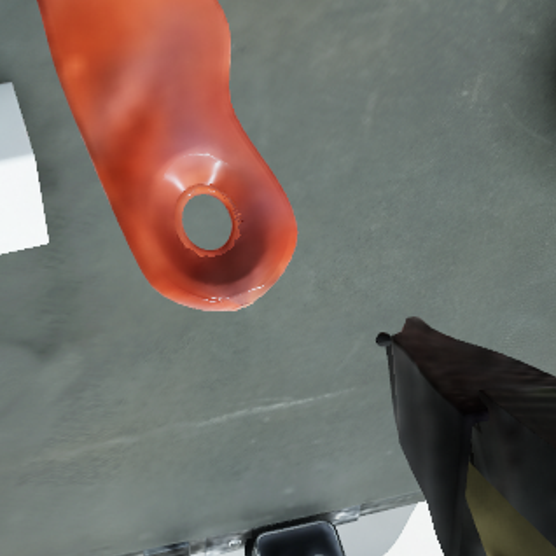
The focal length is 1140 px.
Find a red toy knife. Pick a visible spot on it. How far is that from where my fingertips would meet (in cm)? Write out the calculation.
Where the fingertips would meet: at (146, 353), depth ≈ 15.2 cm
Red toy knife: at (145, 58), depth ≈ 18.0 cm
Forward = object depth - fingertip depth = 18.0 - 15.2 = 2.8 cm
Right of the fingertips ≈ 0.1 cm
Down from the fingertips ≈ -4.4 cm
Straight-line distance = √(forward² + right² + down²) = √(2.8² + 0.1² + (-4.4)²) = 5.2 cm
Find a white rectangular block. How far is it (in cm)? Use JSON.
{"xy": [11, 186], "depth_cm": 33.0}
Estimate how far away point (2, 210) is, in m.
0.336
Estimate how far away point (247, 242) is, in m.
0.177
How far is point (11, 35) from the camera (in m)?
0.338
